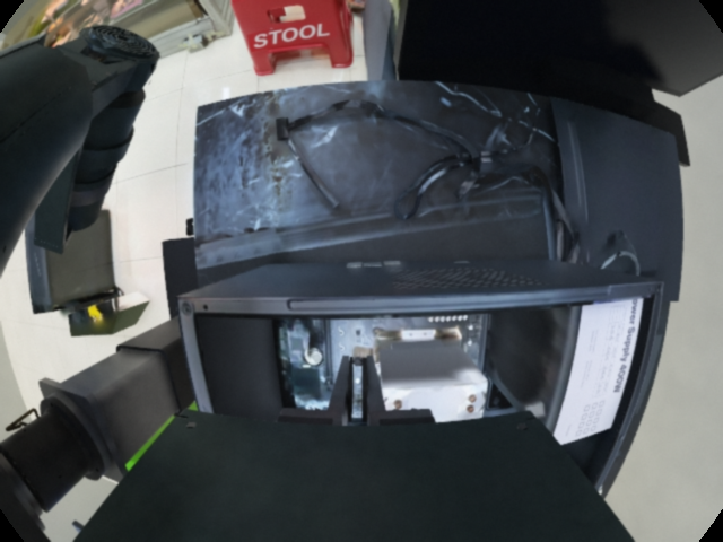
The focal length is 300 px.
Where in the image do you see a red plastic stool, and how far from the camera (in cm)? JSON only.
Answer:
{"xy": [334, 24], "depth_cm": 82.6}

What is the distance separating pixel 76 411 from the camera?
22.4cm

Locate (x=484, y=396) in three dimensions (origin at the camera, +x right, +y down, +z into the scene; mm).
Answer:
(104, 107, 223)

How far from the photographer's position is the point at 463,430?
0.10m

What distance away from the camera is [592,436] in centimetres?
21.8

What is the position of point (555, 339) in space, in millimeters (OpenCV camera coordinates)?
(157, 55, 202)

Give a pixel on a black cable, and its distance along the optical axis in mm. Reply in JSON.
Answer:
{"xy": [552, 194], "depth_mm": 322}

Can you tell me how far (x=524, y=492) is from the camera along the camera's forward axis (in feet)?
0.20

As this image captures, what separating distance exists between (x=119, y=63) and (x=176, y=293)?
1063mm

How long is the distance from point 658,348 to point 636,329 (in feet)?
1.35

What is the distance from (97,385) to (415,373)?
0.43 m

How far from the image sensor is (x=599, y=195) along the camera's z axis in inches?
12.59

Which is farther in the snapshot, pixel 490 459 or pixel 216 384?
pixel 216 384

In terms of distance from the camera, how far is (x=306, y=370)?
347 mm

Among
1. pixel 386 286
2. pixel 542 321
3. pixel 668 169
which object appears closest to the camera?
pixel 386 286

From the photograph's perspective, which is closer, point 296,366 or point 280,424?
point 280,424

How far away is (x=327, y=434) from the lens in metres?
0.10

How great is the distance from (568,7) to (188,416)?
1.714 ft

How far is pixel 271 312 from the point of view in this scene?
0.16 metres
